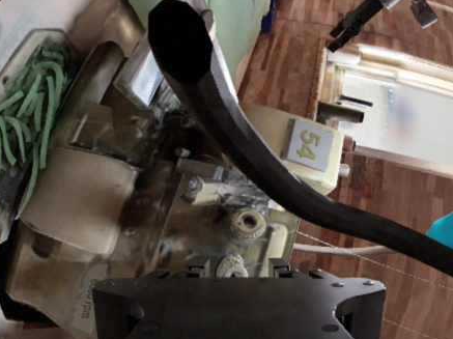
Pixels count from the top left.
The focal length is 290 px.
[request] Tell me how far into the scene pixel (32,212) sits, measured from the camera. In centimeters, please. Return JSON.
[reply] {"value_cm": 18.8}
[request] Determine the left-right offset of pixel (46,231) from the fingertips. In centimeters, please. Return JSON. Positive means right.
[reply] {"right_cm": -14.5}
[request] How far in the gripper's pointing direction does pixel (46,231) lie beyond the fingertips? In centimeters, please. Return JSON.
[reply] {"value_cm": 4.2}
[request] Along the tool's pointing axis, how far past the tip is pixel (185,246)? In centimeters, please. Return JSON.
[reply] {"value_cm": 5.8}
